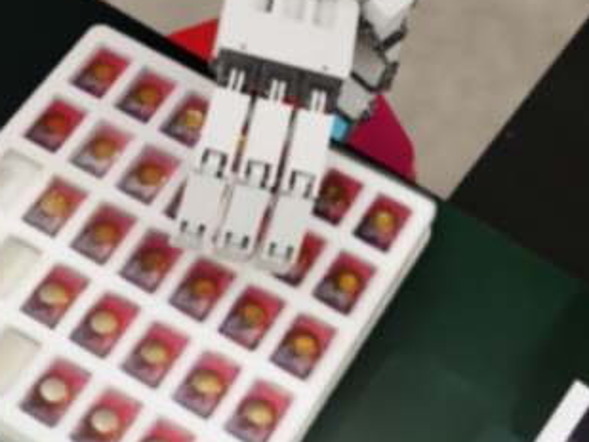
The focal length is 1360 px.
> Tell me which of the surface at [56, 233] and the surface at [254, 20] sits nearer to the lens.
The surface at [254, 20].
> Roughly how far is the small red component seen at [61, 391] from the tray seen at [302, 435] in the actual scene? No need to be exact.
8 inches.
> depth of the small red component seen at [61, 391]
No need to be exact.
43 inches.
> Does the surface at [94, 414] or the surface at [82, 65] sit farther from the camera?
The surface at [82, 65].
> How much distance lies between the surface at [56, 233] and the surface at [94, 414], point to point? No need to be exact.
7 inches.
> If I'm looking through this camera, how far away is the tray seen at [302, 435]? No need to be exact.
44 inches.
